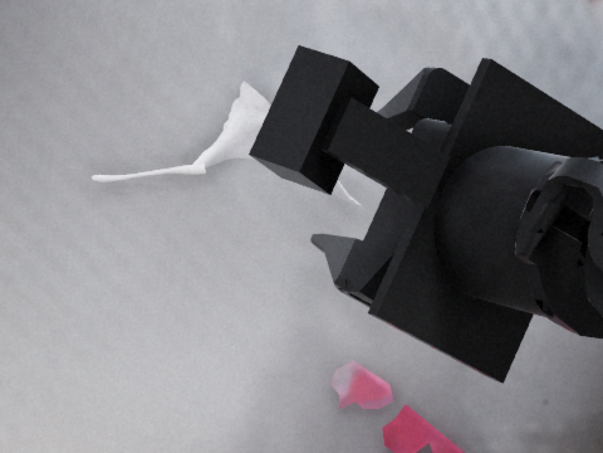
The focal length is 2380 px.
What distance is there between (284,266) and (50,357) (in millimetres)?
106

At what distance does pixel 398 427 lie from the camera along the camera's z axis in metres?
0.999

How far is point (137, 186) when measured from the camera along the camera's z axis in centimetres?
101.8

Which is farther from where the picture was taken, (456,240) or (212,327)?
(212,327)

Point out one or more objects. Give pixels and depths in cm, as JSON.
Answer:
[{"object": "small white wipe", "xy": [243, 122], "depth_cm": 101.1}]

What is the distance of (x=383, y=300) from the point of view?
0.848 metres

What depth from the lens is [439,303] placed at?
2.826 ft

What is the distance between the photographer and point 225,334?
100.8 cm

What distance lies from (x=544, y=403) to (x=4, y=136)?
25.7 cm

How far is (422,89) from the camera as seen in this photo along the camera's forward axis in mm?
879

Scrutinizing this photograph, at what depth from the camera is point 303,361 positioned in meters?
1.006

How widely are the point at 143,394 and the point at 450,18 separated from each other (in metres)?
0.207

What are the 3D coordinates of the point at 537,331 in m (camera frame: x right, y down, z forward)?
(0.099, 0.044, 1.004)

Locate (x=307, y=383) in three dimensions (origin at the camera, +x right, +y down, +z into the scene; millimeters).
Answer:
(2, 66, 1004)

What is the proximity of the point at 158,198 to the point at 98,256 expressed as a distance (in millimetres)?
36

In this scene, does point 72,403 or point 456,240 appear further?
point 72,403

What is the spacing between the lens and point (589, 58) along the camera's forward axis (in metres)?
1.018

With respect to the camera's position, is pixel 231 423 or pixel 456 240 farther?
pixel 231 423
